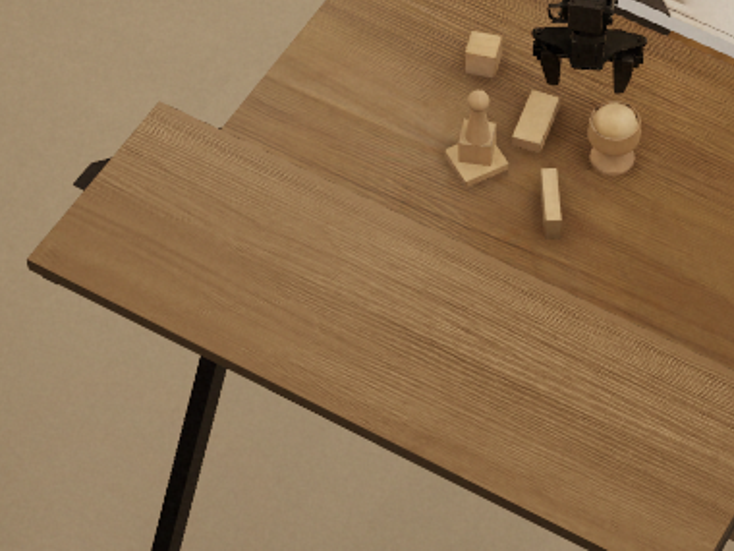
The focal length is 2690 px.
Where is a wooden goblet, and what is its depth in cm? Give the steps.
Pixel: (601, 157)
Endpoints: (589, 138), (639, 138)
Size in the image = 639 - 589 = 50 px
Physical size ~ 4.6 cm
Depth = focal length * physical size / size in the image = 2690 * 4.6 / 50 = 247.5 cm
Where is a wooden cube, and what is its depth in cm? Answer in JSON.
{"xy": [487, 62], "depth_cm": 256.6}
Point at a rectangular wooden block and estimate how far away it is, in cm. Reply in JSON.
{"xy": [547, 109], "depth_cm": 254.1}
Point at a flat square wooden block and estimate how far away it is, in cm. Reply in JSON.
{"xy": [483, 173], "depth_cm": 249.8}
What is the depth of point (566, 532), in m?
2.12
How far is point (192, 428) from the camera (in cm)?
274.3
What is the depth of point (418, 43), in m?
2.61
